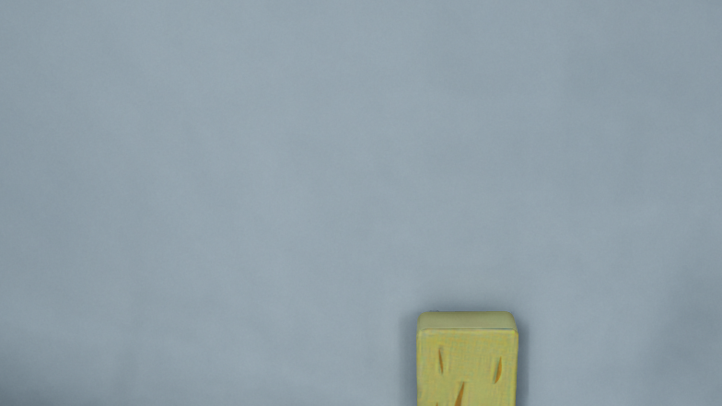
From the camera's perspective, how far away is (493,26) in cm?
14.9

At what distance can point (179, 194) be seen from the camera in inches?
6.62

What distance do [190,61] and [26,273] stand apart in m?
0.071

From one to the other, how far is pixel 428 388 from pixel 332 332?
30 mm

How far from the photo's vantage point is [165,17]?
0.157 meters

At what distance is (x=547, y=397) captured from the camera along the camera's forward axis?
172mm

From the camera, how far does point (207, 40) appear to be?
0.157 metres

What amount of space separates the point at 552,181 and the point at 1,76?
13.3cm

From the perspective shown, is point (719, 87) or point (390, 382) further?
point (390, 382)

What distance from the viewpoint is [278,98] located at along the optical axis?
6.26 inches

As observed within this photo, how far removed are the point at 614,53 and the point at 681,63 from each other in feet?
0.053

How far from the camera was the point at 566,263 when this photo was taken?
0.530 feet

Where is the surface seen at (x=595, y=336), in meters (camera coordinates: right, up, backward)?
(0.063, -0.036, -0.166)

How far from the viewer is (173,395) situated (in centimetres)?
18.4

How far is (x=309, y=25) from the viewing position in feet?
0.505

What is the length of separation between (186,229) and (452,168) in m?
0.069

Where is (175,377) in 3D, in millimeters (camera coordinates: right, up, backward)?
(-50, -47, -182)

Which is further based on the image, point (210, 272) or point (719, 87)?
point (210, 272)

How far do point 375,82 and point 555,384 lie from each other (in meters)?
0.094

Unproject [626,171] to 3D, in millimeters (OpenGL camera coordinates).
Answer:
(66, 8, -154)
